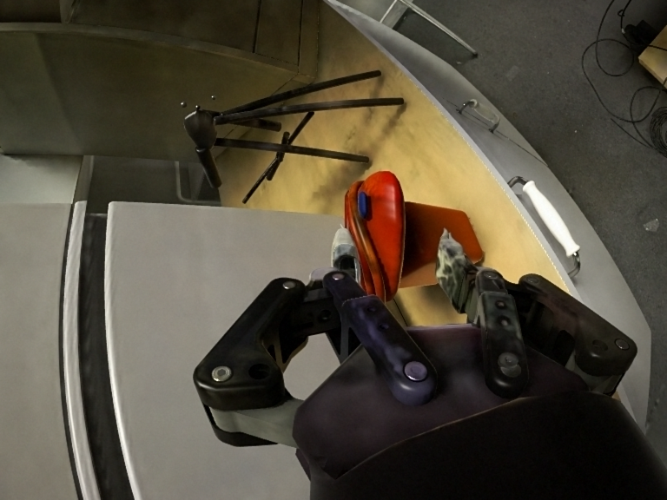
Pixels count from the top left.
sensor-to-black tripod near [199, 133] distance: 31.3 cm
distance from the black tripod near [199, 133] to the surface at [277, 452]: 30.3 cm
real distance the surface at [406, 351] to the surface at [130, 48]: 55.5 cm
